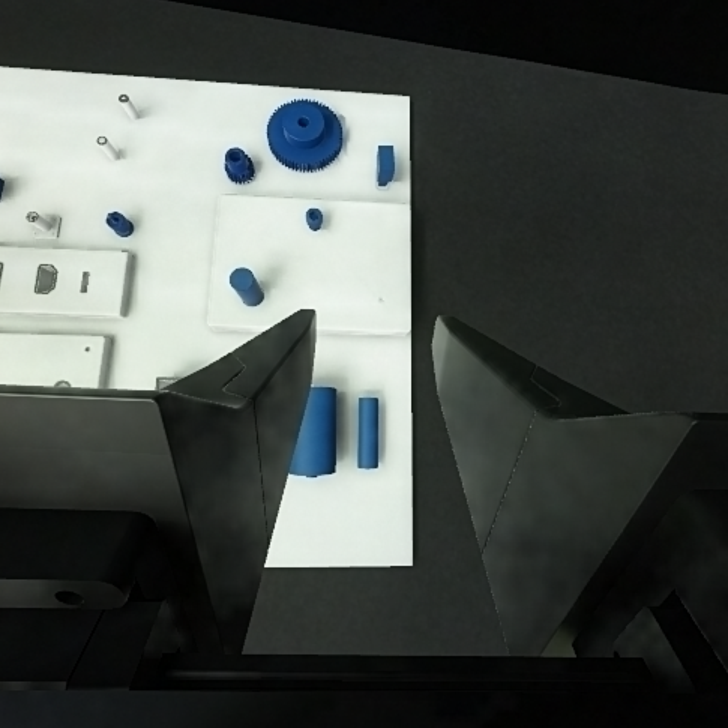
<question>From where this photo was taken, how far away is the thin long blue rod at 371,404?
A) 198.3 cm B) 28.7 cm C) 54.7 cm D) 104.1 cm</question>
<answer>B</answer>
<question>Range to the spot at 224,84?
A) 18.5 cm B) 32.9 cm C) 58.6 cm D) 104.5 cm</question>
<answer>B</answer>
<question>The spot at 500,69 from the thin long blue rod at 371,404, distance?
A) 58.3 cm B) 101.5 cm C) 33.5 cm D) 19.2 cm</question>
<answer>C</answer>
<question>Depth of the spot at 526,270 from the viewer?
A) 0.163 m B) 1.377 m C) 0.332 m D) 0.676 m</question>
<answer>C</answer>
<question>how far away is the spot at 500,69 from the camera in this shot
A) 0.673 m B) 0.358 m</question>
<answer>B</answer>
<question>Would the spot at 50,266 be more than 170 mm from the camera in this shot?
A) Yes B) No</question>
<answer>A</answer>
